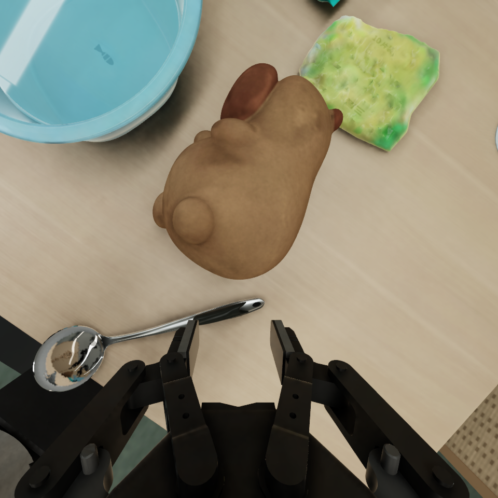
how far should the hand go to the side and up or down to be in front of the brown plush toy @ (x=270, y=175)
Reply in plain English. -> You point straight at the brown plush toy after moving 28 mm right and 110 mm up.
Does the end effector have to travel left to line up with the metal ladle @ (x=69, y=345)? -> yes
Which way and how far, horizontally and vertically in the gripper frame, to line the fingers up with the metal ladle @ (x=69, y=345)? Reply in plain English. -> To line the gripper up with the metal ladle @ (x=69, y=345) in its own frame, it should move 210 mm left and 94 mm down.
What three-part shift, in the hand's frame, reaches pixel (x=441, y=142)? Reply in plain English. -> The three-part move needed to put the fingertips on pixel (x=441, y=142) is 264 mm right, 159 mm up and 172 mm forward.
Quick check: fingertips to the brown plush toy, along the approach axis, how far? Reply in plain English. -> Moving straight along its axis, the tool tip reaches the level of the brown plush toy after 43 mm.
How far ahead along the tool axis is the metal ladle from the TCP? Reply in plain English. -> The metal ladle lies ahead of the gripper tips, along the gripper axis, by 117 mm.
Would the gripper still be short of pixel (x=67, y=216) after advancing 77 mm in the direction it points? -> yes
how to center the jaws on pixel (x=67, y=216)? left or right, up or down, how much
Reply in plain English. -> Aligning the claw with pixel (x=67, y=216) in the gripper's own frame takes 214 mm left and 67 mm up.
